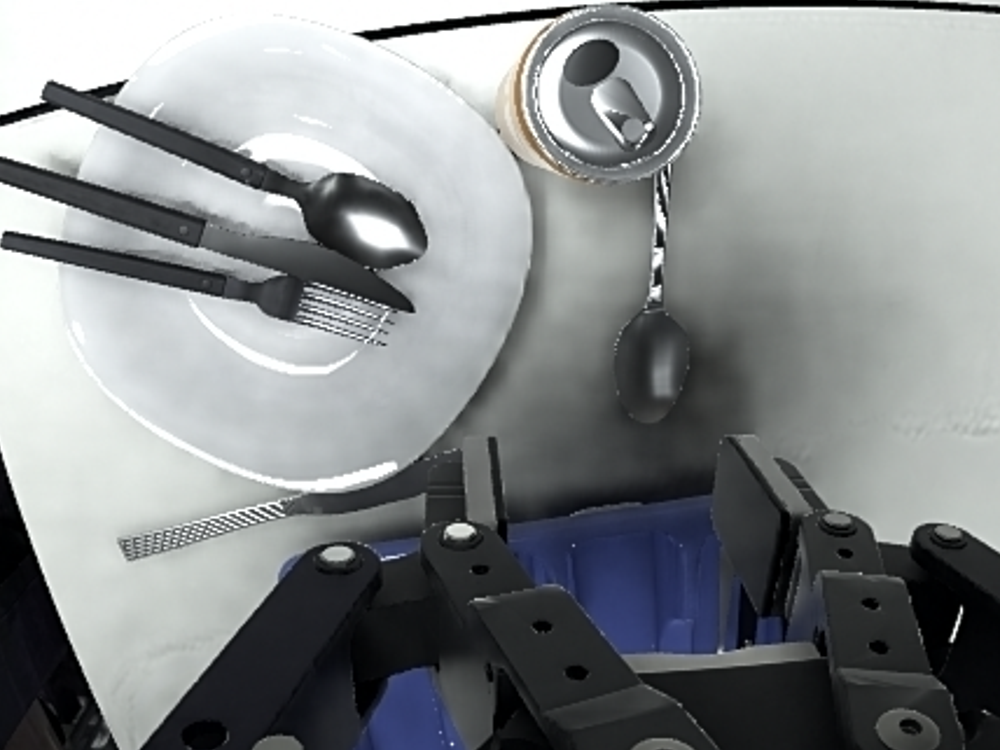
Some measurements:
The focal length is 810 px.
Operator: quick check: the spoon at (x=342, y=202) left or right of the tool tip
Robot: Left, as far as I can tell.
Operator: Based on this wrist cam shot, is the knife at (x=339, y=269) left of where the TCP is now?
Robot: Yes
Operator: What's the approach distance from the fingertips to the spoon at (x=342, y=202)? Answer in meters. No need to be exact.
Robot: That'd be 0.23 m.
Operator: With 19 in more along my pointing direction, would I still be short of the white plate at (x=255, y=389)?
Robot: No
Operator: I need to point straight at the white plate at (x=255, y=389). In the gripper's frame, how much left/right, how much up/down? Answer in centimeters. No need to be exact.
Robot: Move the gripper 13 cm to the left and 6 cm down.
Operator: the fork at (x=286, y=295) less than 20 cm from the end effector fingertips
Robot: No
